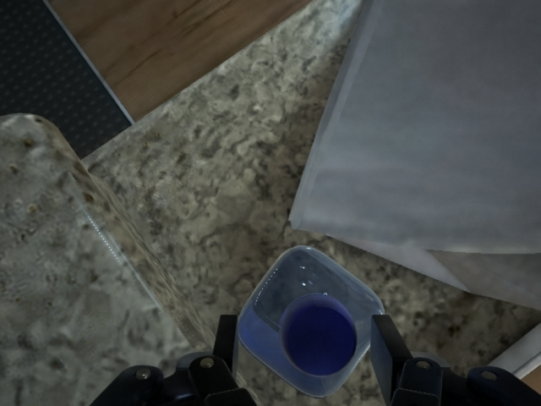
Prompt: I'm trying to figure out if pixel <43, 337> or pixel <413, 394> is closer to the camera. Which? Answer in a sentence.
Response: In this photo, of pixel <43, 337> and pixel <413, 394>, the one closer to the camera is pixel <413, 394>.

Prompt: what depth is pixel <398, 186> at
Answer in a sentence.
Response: In camera coordinates, pixel <398, 186> has a depth of 0.081 m.

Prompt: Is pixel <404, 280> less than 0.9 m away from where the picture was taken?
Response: Yep.

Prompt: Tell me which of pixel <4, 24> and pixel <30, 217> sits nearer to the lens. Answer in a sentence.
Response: When pixel <4, 24> and pixel <30, 217> are compared by distance to the camera, the closer is pixel <30, 217>.

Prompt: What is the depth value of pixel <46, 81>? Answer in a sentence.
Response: In camera coordinates, pixel <46, 81> has a depth of 1.260 m.

